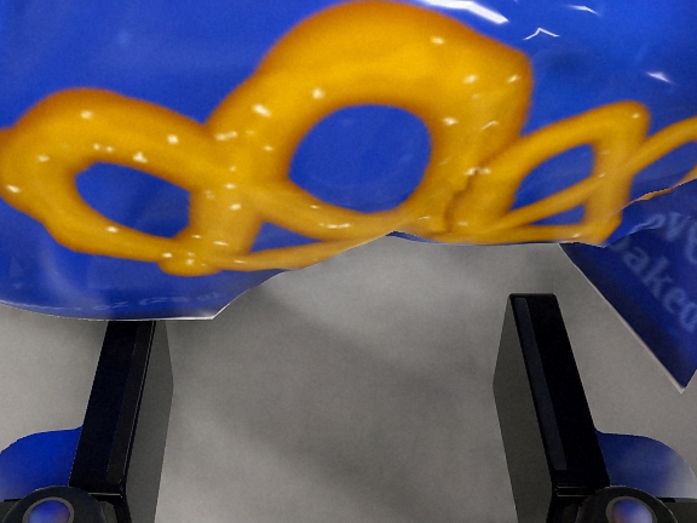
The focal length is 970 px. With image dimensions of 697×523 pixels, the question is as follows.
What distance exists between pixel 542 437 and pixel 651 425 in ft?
0.210

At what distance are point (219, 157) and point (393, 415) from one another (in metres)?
0.091

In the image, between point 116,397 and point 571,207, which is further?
point 116,397

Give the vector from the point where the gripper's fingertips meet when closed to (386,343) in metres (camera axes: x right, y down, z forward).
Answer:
(0.009, 0.004, 0.013)

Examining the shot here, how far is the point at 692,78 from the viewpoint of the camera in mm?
89

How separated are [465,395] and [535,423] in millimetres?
46

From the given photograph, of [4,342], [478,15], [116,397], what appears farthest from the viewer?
[4,342]

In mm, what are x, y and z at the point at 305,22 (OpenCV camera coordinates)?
(-4, -20, 83)

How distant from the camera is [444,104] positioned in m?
0.088

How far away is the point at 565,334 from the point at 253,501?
0.242 ft

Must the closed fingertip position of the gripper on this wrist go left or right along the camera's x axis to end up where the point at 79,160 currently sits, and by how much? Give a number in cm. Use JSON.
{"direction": "left", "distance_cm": 2.5}

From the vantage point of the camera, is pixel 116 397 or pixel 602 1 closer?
pixel 602 1

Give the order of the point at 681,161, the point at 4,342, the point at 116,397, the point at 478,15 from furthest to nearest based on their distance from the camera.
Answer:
the point at 4,342 → the point at 116,397 → the point at 681,161 → the point at 478,15

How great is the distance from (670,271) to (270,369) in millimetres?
73

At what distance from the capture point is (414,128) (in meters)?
0.091

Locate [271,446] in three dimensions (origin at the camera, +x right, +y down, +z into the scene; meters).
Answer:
(-0.014, 0.034, 0.177)

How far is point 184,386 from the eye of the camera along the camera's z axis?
17.0 cm

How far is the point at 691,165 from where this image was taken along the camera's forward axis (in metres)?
0.101

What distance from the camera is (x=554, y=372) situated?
0.133 m

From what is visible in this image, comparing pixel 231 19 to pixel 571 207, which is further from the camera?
pixel 571 207

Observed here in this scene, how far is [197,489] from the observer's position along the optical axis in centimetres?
18.0

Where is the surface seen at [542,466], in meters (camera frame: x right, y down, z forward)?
(0.025, 0.026, 0.124)

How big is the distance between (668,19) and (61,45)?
0.055 metres

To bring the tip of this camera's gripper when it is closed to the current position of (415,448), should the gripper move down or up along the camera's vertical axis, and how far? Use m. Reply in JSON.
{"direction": "down", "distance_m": 0.025}

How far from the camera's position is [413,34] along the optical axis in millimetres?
82

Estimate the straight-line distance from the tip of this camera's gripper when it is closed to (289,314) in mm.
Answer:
12

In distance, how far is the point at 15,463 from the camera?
0.122 meters
